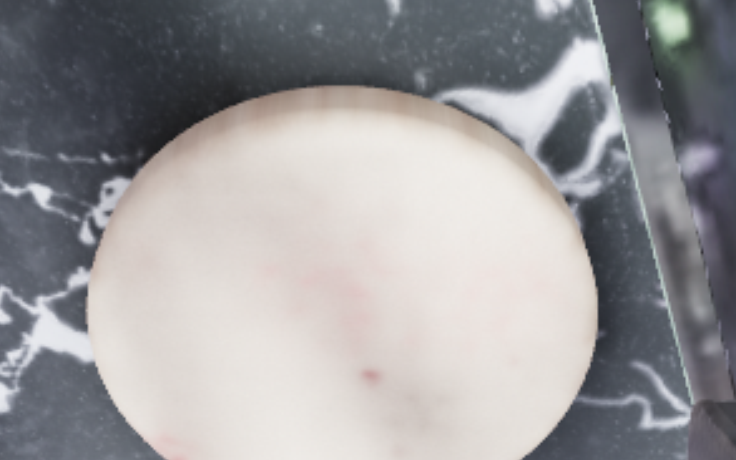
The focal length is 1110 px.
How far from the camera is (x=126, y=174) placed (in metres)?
0.186

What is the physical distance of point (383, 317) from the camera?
0.609 ft

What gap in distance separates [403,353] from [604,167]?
0.152ft

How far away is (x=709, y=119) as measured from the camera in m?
0.186

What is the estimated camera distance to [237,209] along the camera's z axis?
174mm

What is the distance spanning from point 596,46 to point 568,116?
0.042 ft

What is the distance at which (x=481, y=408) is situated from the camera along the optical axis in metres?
0.197

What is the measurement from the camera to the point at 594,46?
0.174 metres

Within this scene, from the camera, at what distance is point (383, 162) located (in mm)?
169

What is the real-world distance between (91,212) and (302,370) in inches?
1.80

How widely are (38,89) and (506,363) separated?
0.297 feet

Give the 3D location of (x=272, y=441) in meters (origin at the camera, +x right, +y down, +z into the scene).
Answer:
(-0.017, 0.038, 0.201)

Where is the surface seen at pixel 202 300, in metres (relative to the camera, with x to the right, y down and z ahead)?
(-0.028, 0.012, 0.183)

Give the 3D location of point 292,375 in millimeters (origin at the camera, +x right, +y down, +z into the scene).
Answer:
(-13, 25, 192)

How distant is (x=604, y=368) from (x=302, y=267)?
0.217ft

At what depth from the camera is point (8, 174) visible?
0.610ft

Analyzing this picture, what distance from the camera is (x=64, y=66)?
0.175 m
